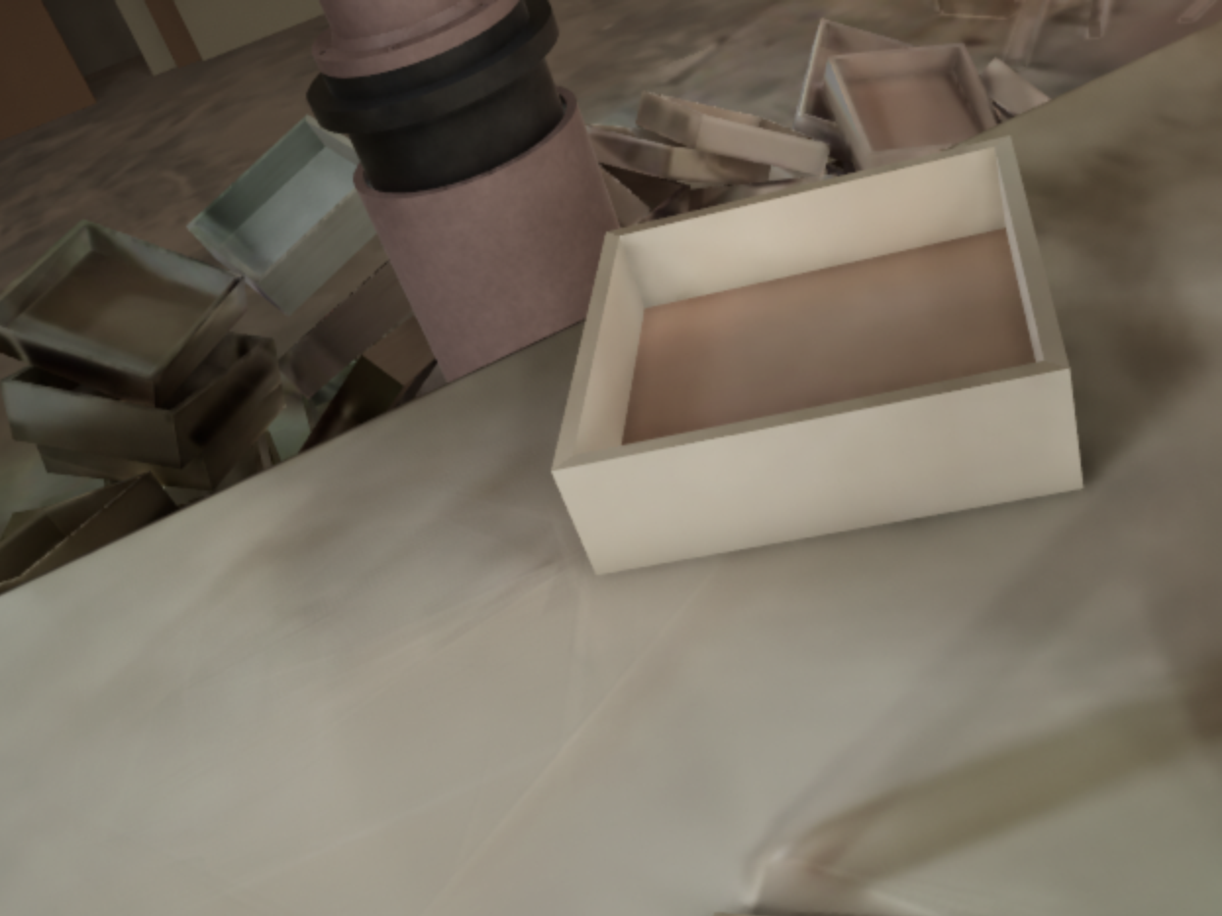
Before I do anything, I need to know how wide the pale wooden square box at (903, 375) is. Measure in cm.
20 centimetres
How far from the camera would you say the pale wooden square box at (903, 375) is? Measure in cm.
60 centimetres
